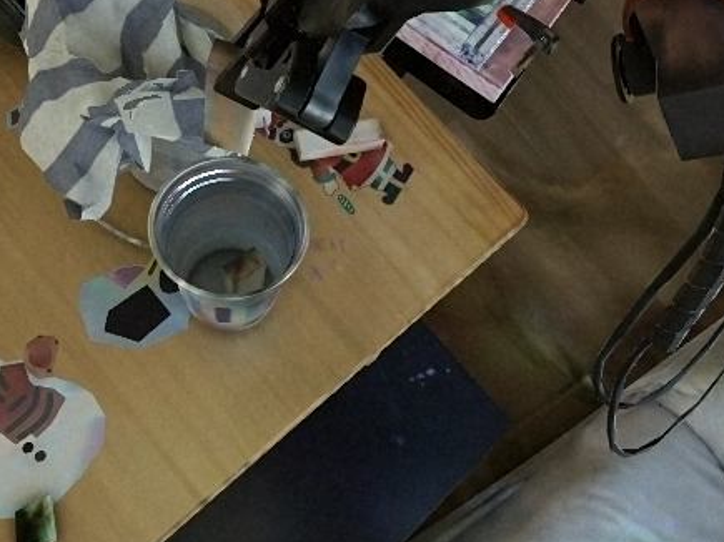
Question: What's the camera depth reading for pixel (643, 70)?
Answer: 18.3 centimeters.

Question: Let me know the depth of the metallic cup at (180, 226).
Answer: 43.9 centimeters.

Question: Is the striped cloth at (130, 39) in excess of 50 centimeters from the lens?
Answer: No.

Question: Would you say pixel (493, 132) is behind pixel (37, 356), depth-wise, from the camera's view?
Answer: Yes.

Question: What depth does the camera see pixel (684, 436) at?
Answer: 124.8 centimeters.

